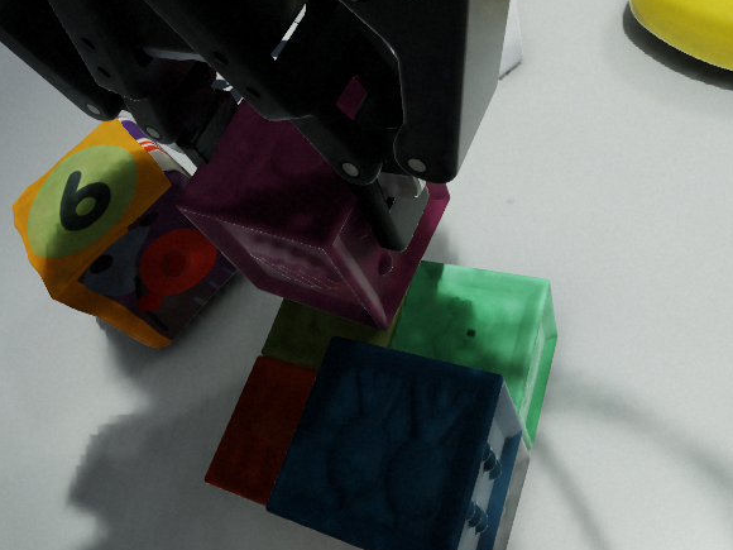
Judging from the image, how far is the spot at (124,460) from the blue building block seen at (389,420) in inches?
Answer: 7.9
Relative to the camera, is the blue building block seen at (389,420) farther off than the spot at (124,460)? Reply YES or NO.
Answer: NO
Now find how far the spot at (525,80) is from the spot at (252,172). In inches, please.
Answer: 9.1
